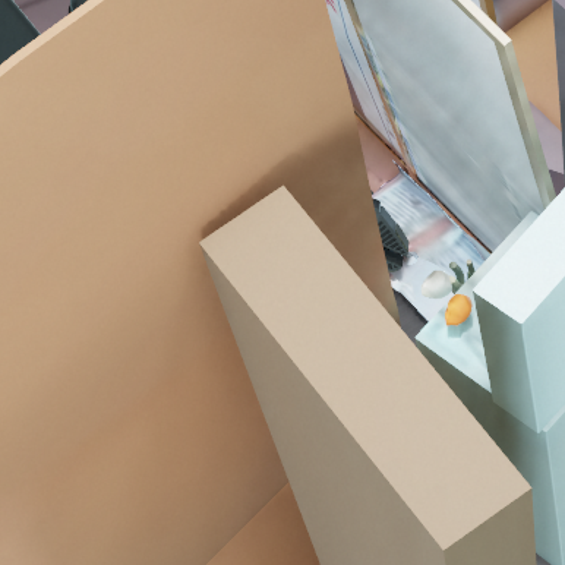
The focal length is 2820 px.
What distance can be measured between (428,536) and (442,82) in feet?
1.741

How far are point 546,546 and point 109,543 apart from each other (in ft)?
1.469

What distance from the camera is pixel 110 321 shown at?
189.6cm

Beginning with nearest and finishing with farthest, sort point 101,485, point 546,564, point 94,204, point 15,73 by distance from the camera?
1. point 15,73
2. point 94,204
3. point 101,485
4. point 546,564

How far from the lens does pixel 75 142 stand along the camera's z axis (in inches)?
69.31

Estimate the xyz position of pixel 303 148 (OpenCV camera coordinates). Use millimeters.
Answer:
(15, -92, 1938)

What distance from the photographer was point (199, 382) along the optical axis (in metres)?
2.048

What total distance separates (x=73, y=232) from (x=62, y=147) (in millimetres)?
78

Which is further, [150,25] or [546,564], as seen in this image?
[546,564]

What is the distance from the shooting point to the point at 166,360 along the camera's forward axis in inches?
78.24

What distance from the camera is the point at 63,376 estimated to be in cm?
189.6

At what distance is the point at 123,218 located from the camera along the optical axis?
1.840 metres

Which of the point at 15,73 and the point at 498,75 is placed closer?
the point at 15,73

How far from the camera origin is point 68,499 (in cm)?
200.9

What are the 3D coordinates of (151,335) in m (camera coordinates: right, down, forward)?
(-0.090, 0.037, 1.948)

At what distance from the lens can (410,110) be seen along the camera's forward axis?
240.6 centimetres

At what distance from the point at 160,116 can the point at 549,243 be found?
14.53 inches
